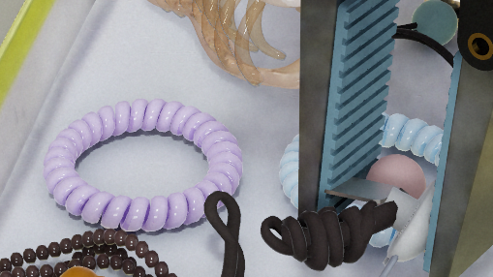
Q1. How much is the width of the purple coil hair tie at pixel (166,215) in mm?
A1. about 54 mm

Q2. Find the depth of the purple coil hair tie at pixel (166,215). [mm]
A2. about 489 mm

